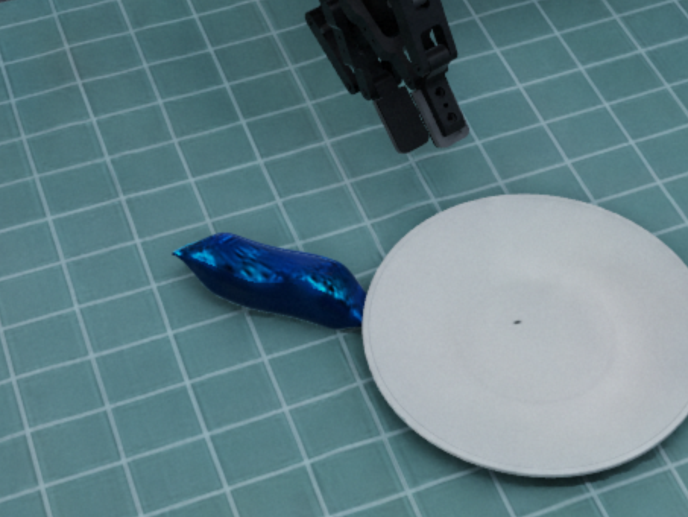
Which is nearest the camera out of the point at [594, 104] and the point at [284, 388]?
The point at [284, 388].
Which is nearest the camera out of the white plate at [509, 312] and the point at [643, 57]?
The white plate at [509, 312].
I'd like to know the distance between the white plate at [509, 312] and the blue snack packet at [321, 289].
117mm.
depth from camera for the blue snack packet at [321, 289]
872mm.
Please give distance of the point at [22, 93] from the point at [129, 122].
84mm.
distance camera the point at [114, 95]
1031mm.
How far is the point at [388, 260] from where the picture was taken?
908mm.
